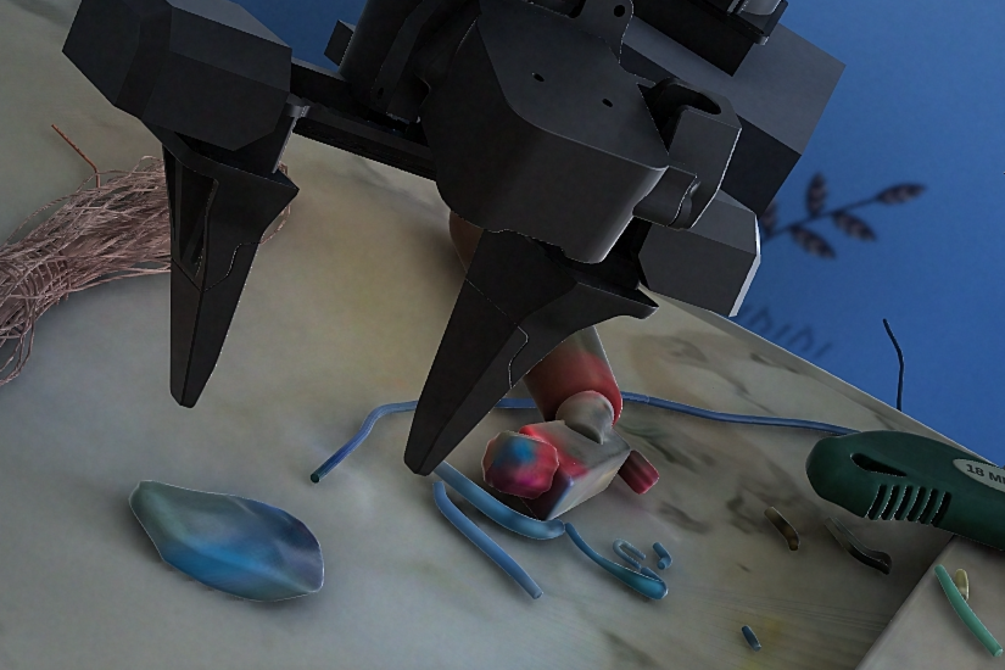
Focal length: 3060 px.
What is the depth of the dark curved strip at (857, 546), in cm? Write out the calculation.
Physical size ≈ 2.7 cm
Endpoints: (823, 522), (891, 569)
Size in the image = sqrt((891 - 823)^2 + (569 - 522)^2) = 83 px
Distance = focal length * physical size / size in the image = 3060 * 2.7 / 83 = 99.5 cm
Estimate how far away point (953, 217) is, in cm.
156.0
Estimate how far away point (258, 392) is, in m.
0.916
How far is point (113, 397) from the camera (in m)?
0.872
